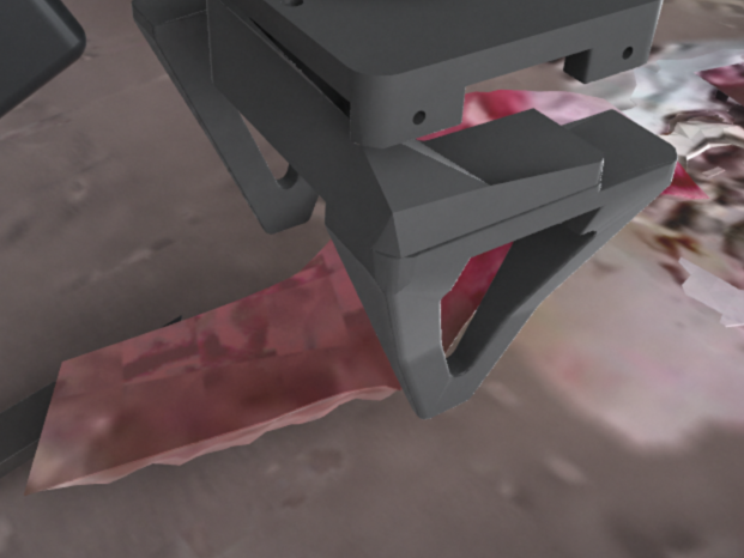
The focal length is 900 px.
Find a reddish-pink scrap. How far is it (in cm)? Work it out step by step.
Position in the image: (231, 378)
Endpoints: (161, 328), (217, 451)
Size in pixels = sqrt((217 - 161)^2 + (451 - 328)^2) = 135 px
Actual size ≈ 3.4 cm
Depth = focal length * actual size / size in pixels = 900 * 3.4 / 135 = 22.7 cm
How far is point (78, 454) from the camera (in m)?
0.193
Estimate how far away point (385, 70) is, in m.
0.136
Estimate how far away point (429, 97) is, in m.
0.141
